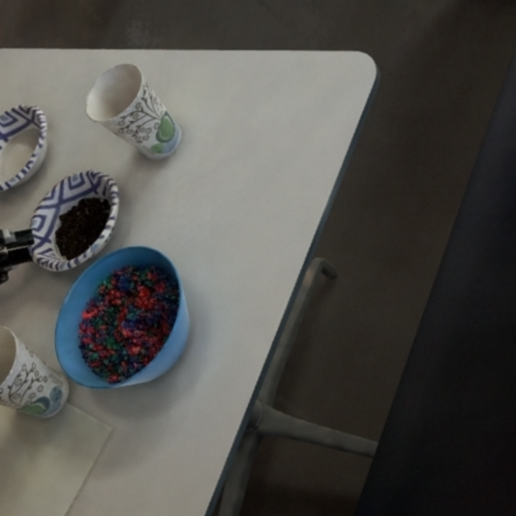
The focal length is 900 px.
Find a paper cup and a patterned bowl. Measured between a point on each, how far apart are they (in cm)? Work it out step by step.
Paper cup: at (117, 109), depth ≈ 117.9 cm
Patterned bowl: at (60, 204), depth ≈ 122.9 cm
Gap in the image plane ≈ 14.8 cm
Depth gap = 122.9 - 117.9 = 5.0 cm
Distance = √(gap in the image plane² + depth gap²) = √(14.8² + 5.0²) = 15.6 cm
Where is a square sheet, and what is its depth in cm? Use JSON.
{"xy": [35, 488], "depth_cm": 105.2}
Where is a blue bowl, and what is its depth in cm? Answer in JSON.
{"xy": [71, 346], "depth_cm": 105.6}
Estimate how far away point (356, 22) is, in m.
2.18
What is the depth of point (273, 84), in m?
1.14
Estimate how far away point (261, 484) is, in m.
1.76
